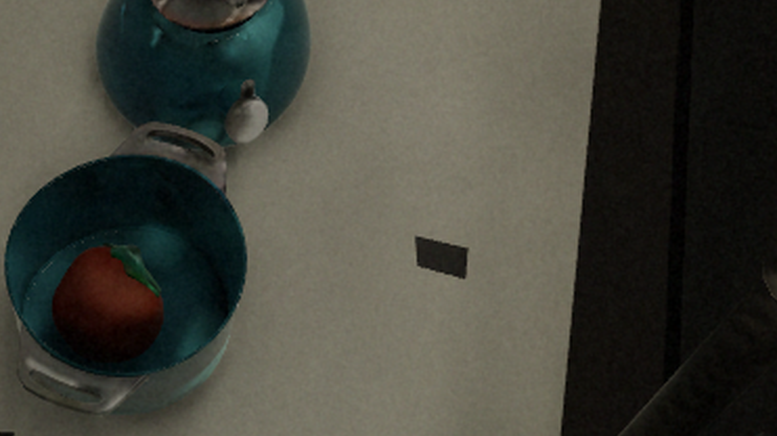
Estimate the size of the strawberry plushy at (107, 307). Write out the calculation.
True span ≈ 6.1 cm
Edges: (107, 243), (107, 362)
Apparent span = 362 - 243 = 119 px
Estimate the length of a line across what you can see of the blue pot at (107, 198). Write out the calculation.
True span ≈ 12.8 cm
Edges: (112, 153), (144, 412)
Apparent span = √((144 - 112)² + (412 - 153)²) = 261 px
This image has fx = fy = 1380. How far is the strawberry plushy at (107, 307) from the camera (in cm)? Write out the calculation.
Depth = focal length · true span / apparent span = 1380 · 6.1 / 119 = 70.7 cm
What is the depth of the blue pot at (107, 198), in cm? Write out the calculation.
Depth = focal length · true span / apparent span = 1380 · 12.8 / 261 = 67.7 cm
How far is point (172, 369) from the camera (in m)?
0.628
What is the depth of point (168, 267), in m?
0.729
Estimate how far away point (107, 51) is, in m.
0.756
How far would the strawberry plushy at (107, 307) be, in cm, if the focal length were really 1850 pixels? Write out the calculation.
Depth = focal length · true span / apparent span = 1850 · 6.1 / 119 = 94.8 cm
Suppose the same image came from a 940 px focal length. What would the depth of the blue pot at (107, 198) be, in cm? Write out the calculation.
Depth = focal length · true span / apparent span = 940 · 12.8 / 261 = 46.1 cm
